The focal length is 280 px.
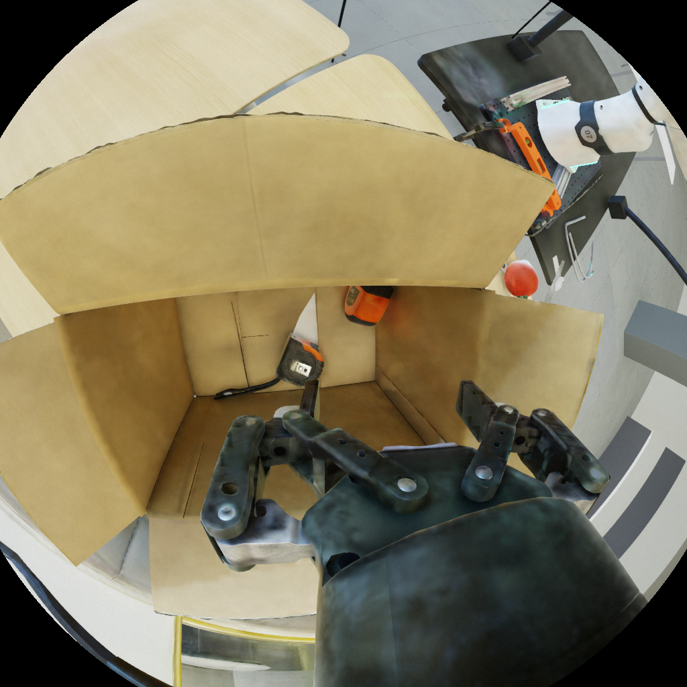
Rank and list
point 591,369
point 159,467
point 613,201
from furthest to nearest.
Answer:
point 613,201 → point 159,467 → point 591,369

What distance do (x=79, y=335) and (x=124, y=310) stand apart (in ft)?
0.267

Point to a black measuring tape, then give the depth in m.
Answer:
(290, 365), 0.417 m

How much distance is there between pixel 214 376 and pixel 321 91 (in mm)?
513

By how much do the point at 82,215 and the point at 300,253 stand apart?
0.383ft

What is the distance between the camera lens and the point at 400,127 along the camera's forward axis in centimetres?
8.5

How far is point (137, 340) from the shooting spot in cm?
24.5

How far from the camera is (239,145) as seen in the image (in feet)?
0.271

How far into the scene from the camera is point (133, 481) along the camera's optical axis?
18.6 cm

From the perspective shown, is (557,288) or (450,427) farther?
(557,288)

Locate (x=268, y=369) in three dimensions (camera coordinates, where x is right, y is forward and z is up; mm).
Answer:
(-124, 446, -43)

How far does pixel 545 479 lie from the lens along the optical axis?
0.089 m

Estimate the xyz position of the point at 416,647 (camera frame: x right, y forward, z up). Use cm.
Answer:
(1.0, 2.0, -4.1)

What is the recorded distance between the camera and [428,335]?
0.976ft

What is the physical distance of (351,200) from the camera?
0.115 m

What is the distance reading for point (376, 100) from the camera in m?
0.341

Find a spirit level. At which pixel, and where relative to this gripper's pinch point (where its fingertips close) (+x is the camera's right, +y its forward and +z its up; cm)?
(522, 141), offset (31.9, 18.1, 41.8)

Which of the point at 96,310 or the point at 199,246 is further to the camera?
the point at 96,310

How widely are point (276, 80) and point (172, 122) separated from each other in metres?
0.181
